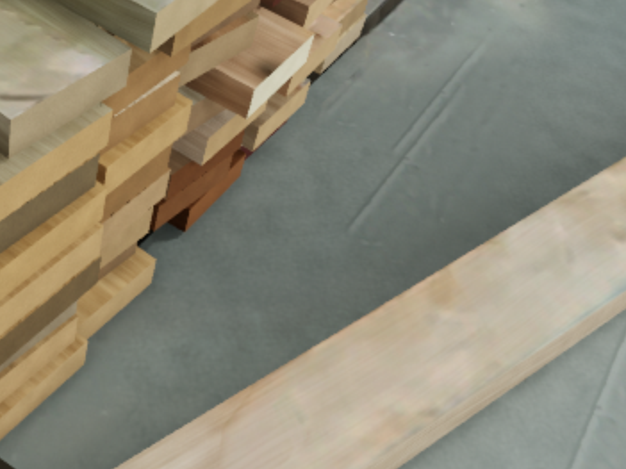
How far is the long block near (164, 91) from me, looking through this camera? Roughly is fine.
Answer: 0.56 meters
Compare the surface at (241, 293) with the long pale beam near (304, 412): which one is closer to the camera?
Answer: the long pale beam near (304, 412)
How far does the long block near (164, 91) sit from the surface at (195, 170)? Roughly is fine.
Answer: 0.12 meters
